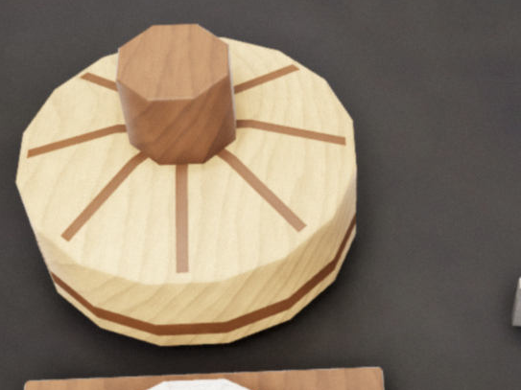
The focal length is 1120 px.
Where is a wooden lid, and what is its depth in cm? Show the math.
Location: (142, 149)
Endpoints: (16, 184), (355, 184)
Apparent size = 355 - 16 = 339 px
Real size ≈ 7.1 cm
Depth = focal length × real size / apparent size = 1120 × 7.1 / 339 = 23.5 cm
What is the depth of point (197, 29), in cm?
22.5
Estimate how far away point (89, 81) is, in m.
0.250
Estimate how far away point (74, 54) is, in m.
0.299
